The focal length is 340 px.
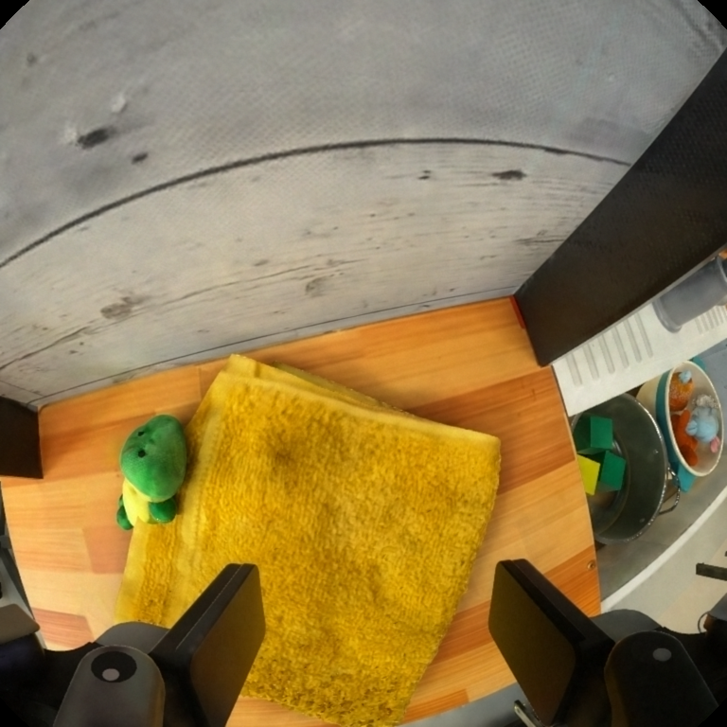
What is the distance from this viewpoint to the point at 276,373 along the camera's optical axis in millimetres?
154

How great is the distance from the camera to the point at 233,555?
0.128 m

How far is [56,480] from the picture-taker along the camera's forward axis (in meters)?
0.145

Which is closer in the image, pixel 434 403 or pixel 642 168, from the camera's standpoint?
pixel 642 168

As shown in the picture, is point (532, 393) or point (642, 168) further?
point (532, 393)

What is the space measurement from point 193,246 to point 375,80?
0.222 feet

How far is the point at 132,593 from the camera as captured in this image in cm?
11.7

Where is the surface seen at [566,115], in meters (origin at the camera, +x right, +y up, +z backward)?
(0.057, 0.070, -0.065)

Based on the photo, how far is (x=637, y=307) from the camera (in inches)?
4.24

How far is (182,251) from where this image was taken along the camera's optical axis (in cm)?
8.8

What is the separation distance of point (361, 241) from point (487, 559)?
171 millimetres

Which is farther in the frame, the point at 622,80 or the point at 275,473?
the point at 275,473

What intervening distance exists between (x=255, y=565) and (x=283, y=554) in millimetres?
75

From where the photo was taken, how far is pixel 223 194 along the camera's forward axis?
0.074 m

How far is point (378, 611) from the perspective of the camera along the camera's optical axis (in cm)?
12.8

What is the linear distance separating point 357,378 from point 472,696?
215mm

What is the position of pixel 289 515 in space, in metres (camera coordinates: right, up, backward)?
(-0.032, -0.065, -0.134)
